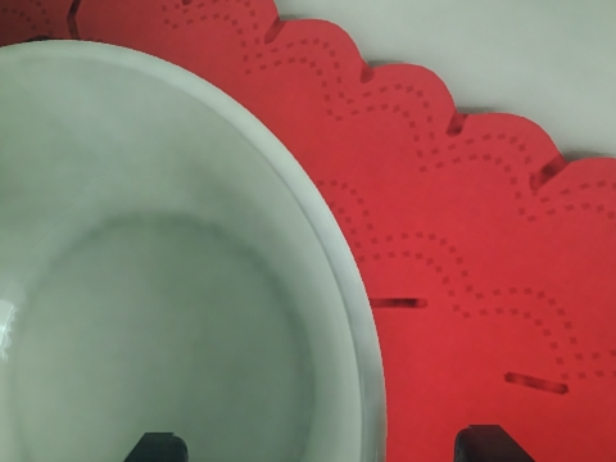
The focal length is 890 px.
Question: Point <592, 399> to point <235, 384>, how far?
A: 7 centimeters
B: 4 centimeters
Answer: A

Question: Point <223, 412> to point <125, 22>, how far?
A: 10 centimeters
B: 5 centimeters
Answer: A

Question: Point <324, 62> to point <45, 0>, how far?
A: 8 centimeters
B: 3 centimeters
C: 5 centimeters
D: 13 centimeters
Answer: A

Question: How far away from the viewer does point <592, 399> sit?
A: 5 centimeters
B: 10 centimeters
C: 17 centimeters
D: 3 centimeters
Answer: C

